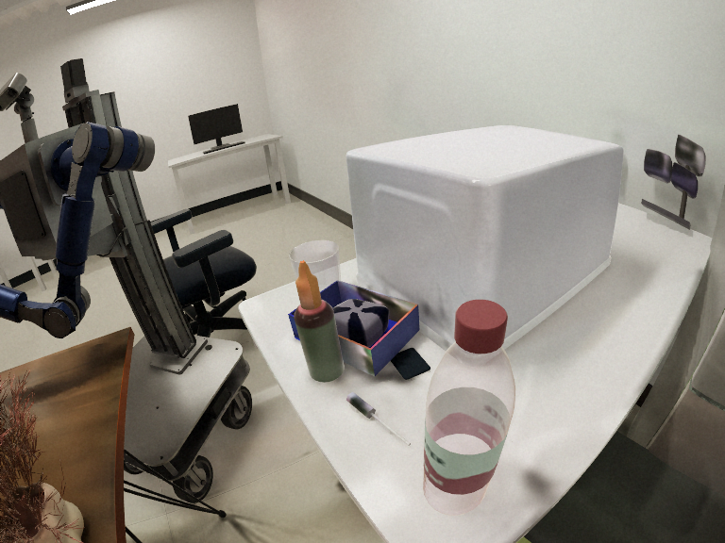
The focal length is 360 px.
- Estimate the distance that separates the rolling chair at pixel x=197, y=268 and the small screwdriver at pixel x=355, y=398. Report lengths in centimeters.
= 133.6
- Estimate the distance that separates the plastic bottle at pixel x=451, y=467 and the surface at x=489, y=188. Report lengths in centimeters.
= 27.7
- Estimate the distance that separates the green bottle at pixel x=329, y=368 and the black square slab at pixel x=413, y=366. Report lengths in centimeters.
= 11.7
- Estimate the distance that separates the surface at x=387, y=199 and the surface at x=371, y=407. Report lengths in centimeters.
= 29.4
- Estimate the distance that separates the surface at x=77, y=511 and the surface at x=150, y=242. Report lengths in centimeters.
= 88.5
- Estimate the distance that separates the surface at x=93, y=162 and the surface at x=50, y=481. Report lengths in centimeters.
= 51.7
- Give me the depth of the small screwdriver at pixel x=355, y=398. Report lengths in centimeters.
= 43.5
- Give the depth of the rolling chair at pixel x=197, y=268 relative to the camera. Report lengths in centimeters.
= 152.8
